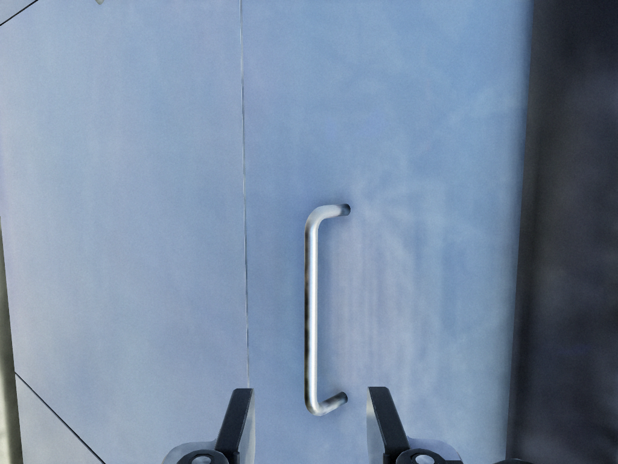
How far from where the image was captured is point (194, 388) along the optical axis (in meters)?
0.37

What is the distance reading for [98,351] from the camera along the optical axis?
1.638 feet

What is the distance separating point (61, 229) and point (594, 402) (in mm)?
524

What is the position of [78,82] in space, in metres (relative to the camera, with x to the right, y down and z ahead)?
(-0.218, -0.141, 0.465)

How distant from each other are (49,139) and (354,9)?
16.83 inches

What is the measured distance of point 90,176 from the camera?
18.42 inches

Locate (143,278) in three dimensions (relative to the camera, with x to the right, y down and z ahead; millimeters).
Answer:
(-139, 39, 413)

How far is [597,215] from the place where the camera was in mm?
161

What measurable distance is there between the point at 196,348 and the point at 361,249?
18.0 cm

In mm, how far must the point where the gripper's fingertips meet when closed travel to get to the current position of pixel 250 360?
168

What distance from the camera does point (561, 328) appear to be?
17.3 cm

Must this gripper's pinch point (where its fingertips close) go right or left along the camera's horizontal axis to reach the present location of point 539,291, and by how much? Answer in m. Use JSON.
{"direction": "right", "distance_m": 0.082}

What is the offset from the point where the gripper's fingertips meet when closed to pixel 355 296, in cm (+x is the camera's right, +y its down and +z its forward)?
(2.3, -2.6, 9.3)

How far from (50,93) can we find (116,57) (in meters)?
0.16

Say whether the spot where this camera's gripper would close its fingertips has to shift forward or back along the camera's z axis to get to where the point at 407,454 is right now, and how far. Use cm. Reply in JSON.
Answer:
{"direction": "back", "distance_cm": 4.5}

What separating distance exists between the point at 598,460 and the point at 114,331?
0.41 metres

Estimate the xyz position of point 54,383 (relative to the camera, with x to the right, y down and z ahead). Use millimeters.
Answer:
(-318, 189, 614)

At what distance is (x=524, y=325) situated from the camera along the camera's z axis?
18.2 centimetres

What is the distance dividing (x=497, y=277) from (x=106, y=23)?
0.38m

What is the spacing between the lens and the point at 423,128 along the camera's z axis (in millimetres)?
213

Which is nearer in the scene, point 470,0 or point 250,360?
point 470,0

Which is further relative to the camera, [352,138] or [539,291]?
[352,138]

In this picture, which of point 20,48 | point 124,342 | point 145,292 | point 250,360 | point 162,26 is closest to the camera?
point 250,360

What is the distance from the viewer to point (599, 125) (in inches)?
6.21

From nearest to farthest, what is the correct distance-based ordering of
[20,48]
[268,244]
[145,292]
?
[268,244] < [145,292] < [20,48]

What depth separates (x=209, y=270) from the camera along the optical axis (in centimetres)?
34.1

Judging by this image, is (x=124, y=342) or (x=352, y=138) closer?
(x=352, y=138)
